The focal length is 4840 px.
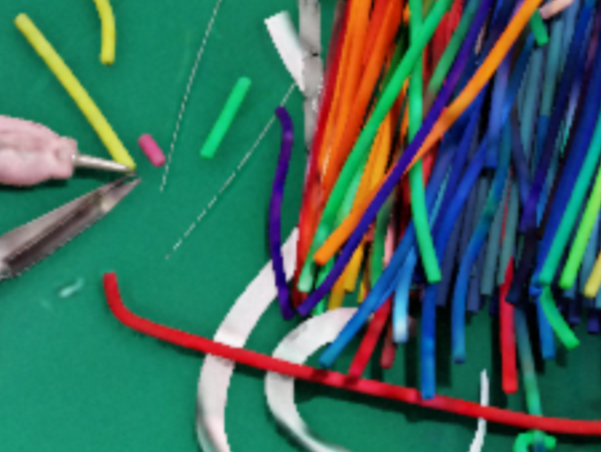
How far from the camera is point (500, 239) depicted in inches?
85.25

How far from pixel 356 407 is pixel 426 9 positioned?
19.2 centimetres

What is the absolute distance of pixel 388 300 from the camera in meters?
2.139

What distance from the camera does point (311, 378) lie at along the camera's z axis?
84.28 inches

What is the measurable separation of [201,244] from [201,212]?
1.6 centimetres

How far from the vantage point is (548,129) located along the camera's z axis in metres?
2.173

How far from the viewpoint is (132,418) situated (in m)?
2.150

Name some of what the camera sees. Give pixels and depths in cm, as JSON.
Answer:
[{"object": "long red pipe cleaner", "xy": [108, 284], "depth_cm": 216.9}]

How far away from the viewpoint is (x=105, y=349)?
2.165m

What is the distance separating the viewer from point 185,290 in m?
2.178

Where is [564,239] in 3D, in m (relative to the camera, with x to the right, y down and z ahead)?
(0.117, 0.006, 2.136)

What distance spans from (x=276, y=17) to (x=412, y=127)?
115 mm

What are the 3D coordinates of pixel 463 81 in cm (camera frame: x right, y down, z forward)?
(7.4, -6.5, 218.6)

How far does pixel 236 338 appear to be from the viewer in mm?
2164

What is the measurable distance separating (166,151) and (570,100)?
0.186 m
